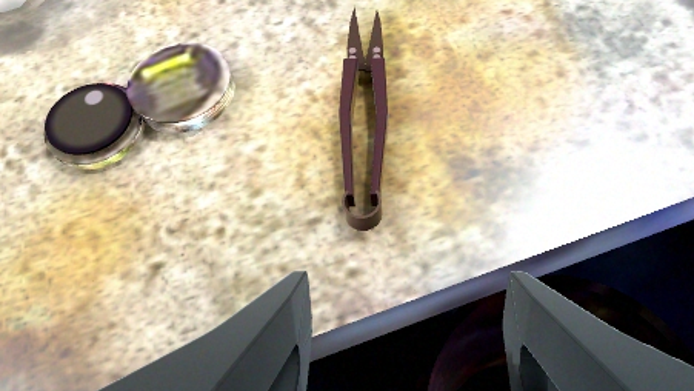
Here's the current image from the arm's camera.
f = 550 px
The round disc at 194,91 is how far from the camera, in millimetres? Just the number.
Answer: 218
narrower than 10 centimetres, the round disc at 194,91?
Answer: yes
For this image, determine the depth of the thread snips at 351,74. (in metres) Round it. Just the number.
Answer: 0.22
